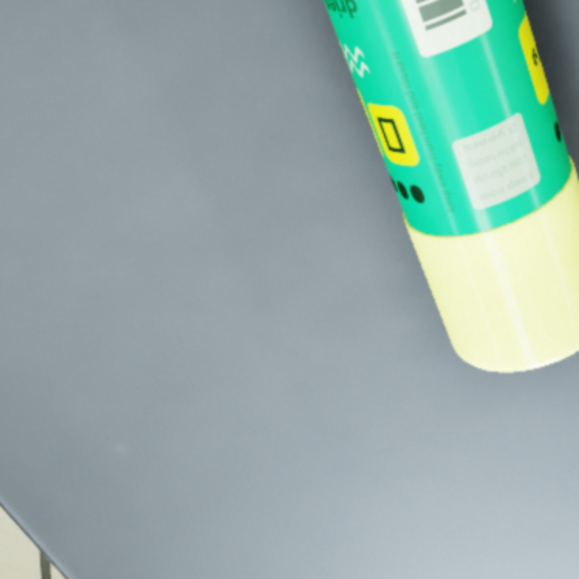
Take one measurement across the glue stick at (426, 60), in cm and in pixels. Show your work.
Physical size ≈ 2.9 cm
Edge pixels: (356, 87), (529, 22)
Size in the image = √((529 - 356)² + (87 - 22)²) = 185 px
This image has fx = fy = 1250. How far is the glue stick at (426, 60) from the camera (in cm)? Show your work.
Depth = focal length · physical size / size in the image = 1250 · 2.9 / 185 = 19.6 cm
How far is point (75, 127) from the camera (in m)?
0.23
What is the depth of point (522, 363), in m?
0.22
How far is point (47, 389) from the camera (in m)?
0.26
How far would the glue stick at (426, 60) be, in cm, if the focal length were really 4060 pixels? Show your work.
Depth = focal length · physical size / size in the image = 4060 · 2.9 / 185 = 63.6 cm
